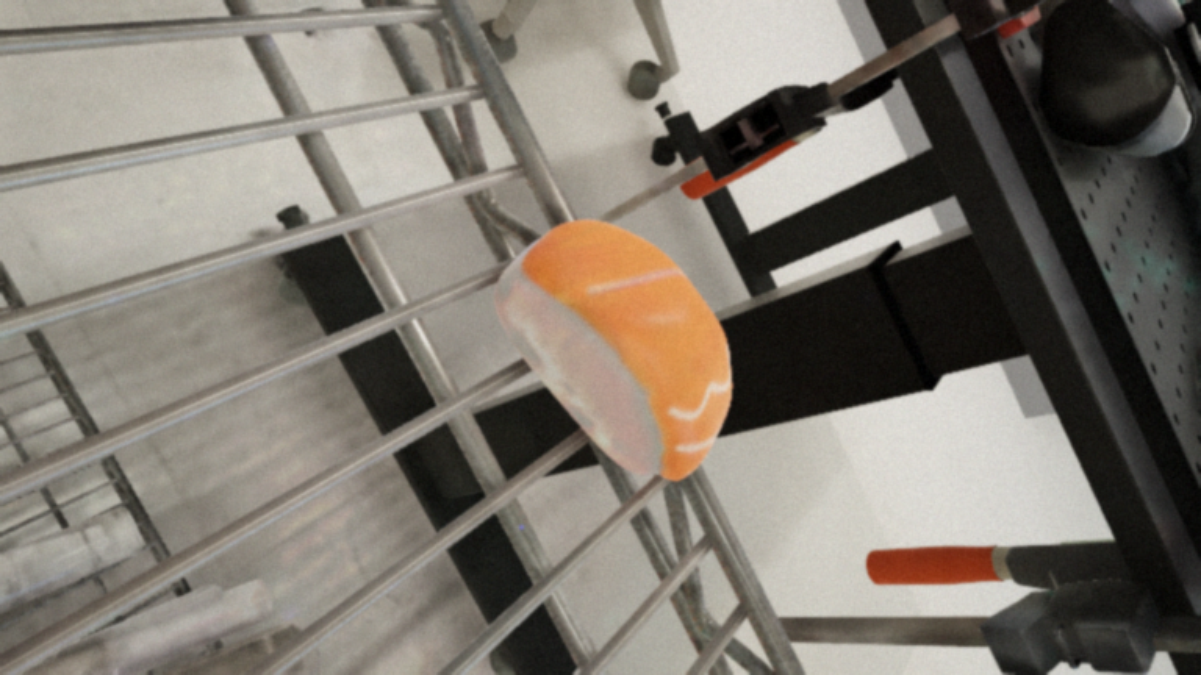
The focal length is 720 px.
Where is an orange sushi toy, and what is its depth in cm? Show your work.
Pixel: (618, 355)
Edges: (538, 239), (712, 444)
Apparent size = sqrt((712 - 538)^2 + (444 - 239)^2) = 269 px
Physical size: about 5.6 cm
Distance from the camera = focal length * physical size / apparent size = 720 * 5.6 / 269 = 15.0 cm
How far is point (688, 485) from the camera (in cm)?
17.3
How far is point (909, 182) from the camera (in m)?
1.137
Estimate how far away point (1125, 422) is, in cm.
30.5
